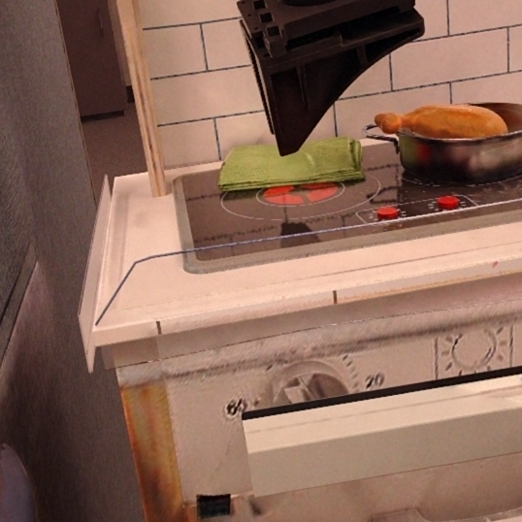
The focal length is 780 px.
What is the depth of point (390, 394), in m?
0.292
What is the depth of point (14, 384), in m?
0.535
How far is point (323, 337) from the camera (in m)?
0.408
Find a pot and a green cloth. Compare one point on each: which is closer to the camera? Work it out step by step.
Pot: at (447, 153), depth ≈ 49.3 cm
Green cloth: at (261, 161), depth ≈ 58.5 cm
Comparison: 49.3 < 58.5
Closer to the camera: pot
